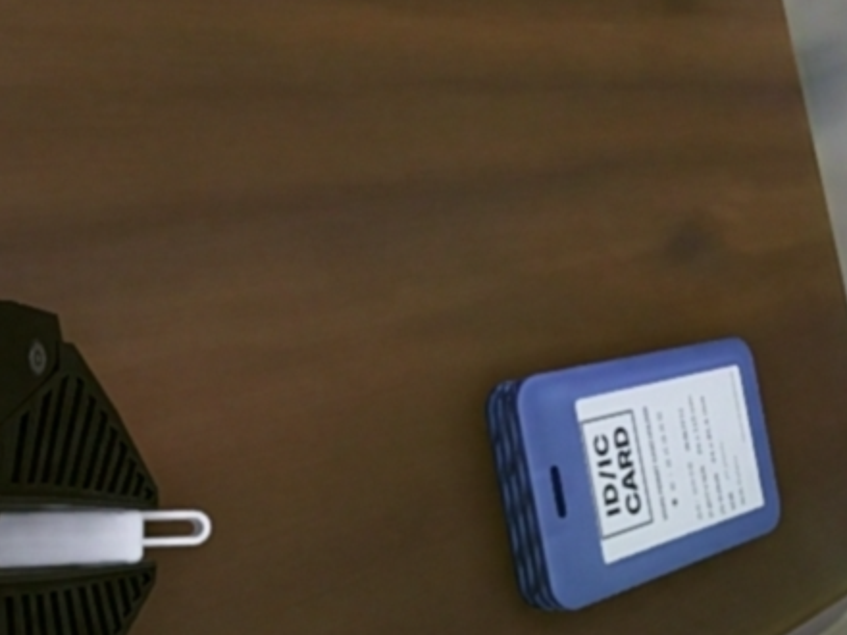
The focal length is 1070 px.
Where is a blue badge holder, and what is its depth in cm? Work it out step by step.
Location: (686, 414)
Endpoints: (627, 358), (667, 572)
Span in pixels = sqrt((667 - 627)**2 + (572 - 358)**2) = 218 px
Real span ~ 6.8 cm
Depth = focal length * real span / span in pixels = 1070 * 6.8 / 218 = 33.4 cm
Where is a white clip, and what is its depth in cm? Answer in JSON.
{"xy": [62, 533], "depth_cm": 18.7}
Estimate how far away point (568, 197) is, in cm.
34.6
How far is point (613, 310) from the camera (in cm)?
35.3
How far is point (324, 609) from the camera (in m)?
0.269
